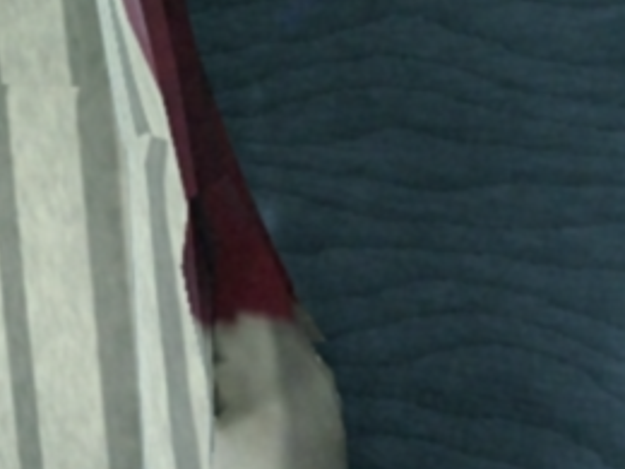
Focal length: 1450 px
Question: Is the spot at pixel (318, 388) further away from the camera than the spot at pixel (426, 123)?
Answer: no

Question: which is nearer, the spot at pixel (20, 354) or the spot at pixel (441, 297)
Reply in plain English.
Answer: When the spot at pixel (20, 354) and the spot at pixel (441, 297) are compared by distance to the camera, the closer is the spot at pixel (441, 297).

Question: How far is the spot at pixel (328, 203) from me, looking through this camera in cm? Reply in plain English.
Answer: From where the picture was taken, the spot at pixel (328, 203) is about 18.3 cm away.

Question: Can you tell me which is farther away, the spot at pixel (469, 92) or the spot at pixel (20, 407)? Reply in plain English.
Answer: Of the spot at pixel (469, 92) and the spot at pixel (20, 407), the more distant from the viewpoint is the spot at pixel (20, 407).

